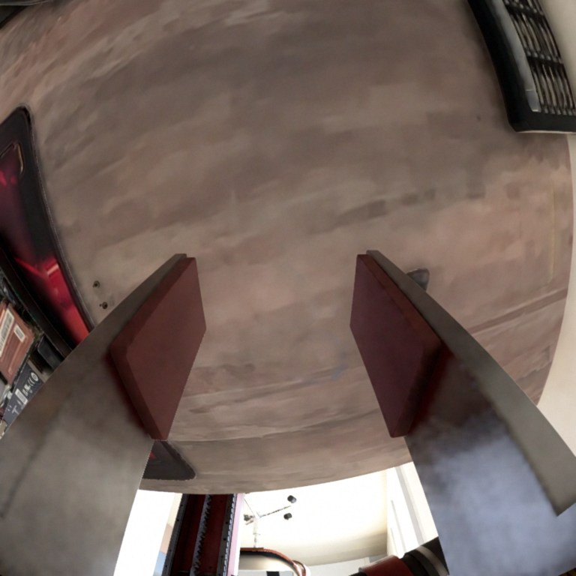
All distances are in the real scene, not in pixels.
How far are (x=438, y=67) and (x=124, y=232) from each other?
0.18m

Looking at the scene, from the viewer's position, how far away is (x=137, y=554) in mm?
614

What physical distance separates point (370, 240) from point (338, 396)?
0.10 meters

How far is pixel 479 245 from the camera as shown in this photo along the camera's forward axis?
130 mm

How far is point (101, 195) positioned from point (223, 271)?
0.08 metres

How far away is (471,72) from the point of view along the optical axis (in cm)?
9.5

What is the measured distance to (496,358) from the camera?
0.16 m

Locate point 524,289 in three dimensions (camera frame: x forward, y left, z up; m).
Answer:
(0.139, -0.156, -0.001)

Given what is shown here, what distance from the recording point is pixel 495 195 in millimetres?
119

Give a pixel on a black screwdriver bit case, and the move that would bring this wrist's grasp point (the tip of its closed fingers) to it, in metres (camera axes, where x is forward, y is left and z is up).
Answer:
[524, 122], offset (0.013, -0.127, 0.088)

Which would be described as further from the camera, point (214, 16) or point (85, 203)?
point (85, 203)

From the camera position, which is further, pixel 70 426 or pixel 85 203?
pixel 85 203

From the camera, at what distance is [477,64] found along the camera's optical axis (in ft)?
0.30

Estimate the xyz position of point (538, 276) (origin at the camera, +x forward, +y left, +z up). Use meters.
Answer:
(0.136, -0.169, 0.008)

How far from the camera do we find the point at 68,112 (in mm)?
100

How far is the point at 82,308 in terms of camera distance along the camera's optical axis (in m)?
0.14

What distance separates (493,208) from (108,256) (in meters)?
0.21
